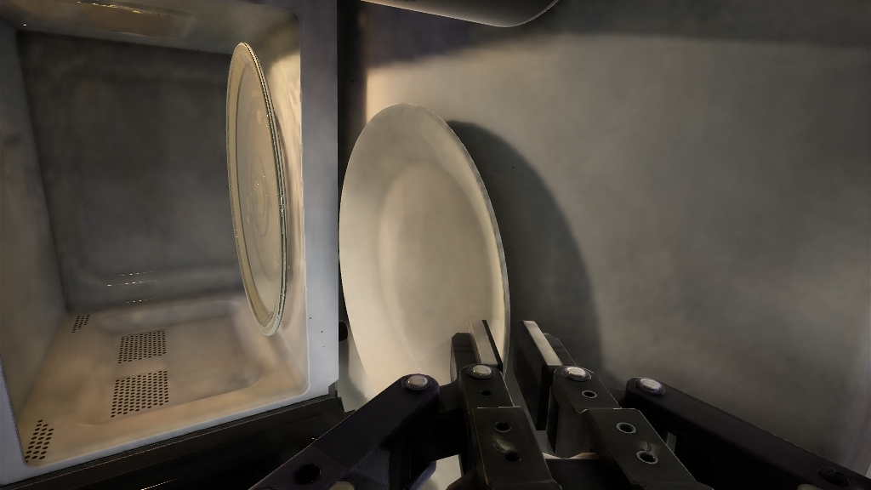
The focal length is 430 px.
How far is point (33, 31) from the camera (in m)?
0.40
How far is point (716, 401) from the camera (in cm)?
12.4
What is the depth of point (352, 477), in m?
0.09
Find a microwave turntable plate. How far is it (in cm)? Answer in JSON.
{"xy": [253, 158], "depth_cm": 41.6}
